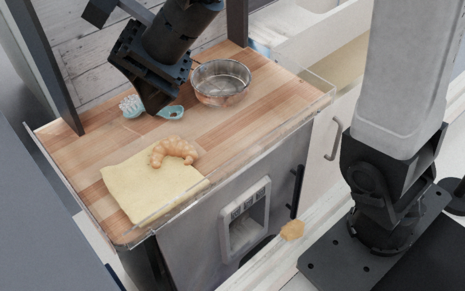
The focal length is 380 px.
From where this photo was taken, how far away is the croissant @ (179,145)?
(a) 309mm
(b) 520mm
b
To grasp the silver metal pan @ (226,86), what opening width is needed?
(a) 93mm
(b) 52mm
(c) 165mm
a
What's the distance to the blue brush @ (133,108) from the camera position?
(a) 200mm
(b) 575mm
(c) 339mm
b
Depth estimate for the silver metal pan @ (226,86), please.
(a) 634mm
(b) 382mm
a
